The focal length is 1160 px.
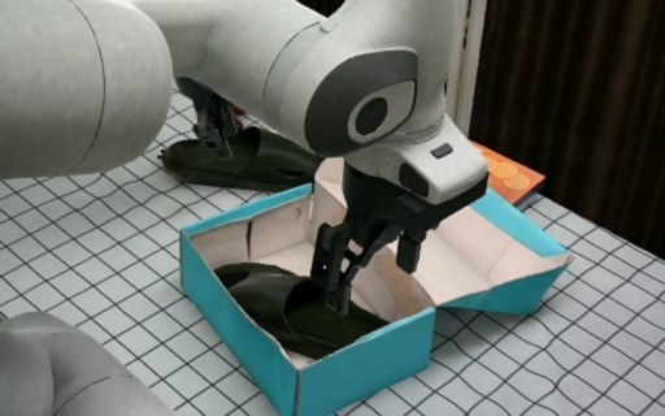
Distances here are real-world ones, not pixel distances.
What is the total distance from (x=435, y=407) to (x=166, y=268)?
1.371ft

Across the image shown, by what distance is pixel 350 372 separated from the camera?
134.4 cm

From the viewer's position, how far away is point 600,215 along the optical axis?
2054mm

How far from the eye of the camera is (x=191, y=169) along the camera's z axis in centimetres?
168.7

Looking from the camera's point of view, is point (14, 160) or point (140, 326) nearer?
point (14, 160)

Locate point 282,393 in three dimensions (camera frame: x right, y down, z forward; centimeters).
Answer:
(-5.8, 21.5, 134.2)

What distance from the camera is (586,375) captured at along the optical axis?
1.436m

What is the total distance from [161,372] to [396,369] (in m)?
0.286

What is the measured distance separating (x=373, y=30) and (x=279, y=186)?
83.8 cm

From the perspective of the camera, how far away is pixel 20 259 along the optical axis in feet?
5.113

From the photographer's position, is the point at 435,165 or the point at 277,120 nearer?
the point at 277,120

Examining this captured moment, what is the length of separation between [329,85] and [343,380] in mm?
583

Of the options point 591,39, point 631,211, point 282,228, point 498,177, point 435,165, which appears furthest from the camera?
point 631,211

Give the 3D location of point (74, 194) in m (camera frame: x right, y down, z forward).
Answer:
(-0.373, -0.020, 1.671)

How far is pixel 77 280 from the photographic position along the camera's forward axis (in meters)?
1.531

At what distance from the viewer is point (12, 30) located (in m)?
0.624

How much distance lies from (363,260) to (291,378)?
32.1 centimetres

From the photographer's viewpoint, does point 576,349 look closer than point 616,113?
Yes

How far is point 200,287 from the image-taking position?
1.463 m

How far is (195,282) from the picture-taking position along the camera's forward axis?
1.474 metres

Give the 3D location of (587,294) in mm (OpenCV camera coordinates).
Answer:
(342, 116, 1551)

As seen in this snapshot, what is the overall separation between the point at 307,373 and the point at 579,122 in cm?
82.7

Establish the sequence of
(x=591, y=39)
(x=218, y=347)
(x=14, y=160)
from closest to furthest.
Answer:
(x=14, y=160)
(x=218, y=347)
(x=591, y=39)
